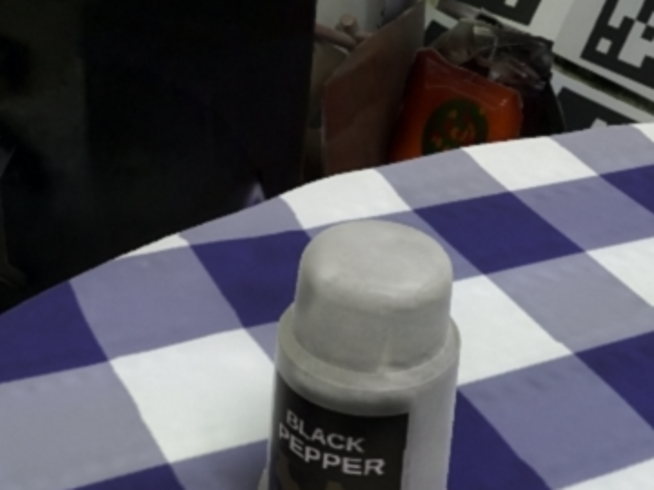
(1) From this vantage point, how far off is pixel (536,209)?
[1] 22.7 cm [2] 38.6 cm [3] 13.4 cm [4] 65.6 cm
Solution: 2
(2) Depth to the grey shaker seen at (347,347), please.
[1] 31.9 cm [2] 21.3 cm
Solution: 2
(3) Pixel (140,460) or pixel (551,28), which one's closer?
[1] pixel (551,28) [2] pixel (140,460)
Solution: 2
